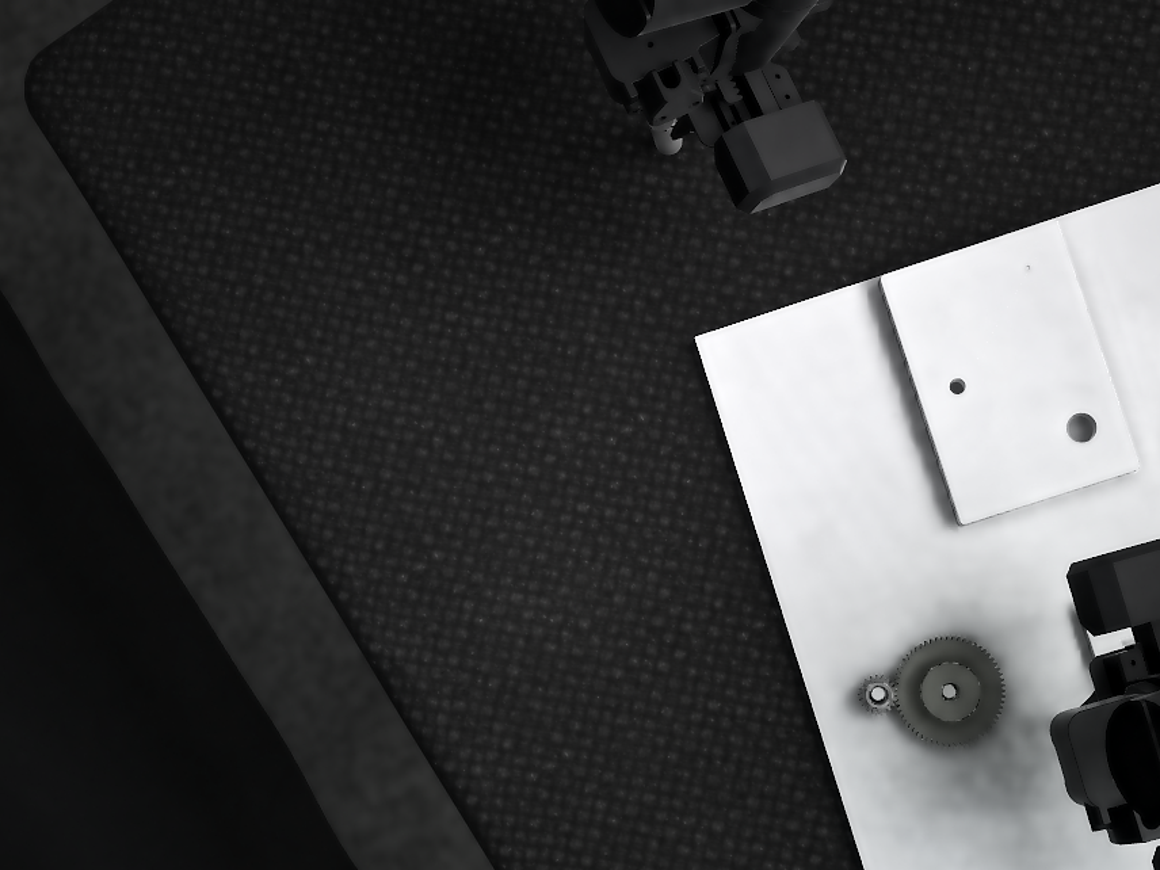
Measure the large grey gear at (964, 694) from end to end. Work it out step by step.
Actual span: about 5.9 cm
Endpoints: (898, 678), (1000, 703)
Span in pixels = sqrt((1000 - 898)^2 + (703 - 678)^2) = 105 px
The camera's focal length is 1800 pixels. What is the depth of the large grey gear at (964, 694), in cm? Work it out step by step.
Distance = focal length * actual span / span in pixels = 1800 * 5.9 / 105 = 101.1 cm
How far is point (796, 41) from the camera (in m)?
0.923
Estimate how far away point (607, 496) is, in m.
1.063
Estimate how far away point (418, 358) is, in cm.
108.0
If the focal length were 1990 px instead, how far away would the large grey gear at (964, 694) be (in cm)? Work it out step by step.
Distance = focal length * actual span / span in pixels = 1990 * 5.9 / 105 = 111.8 cm
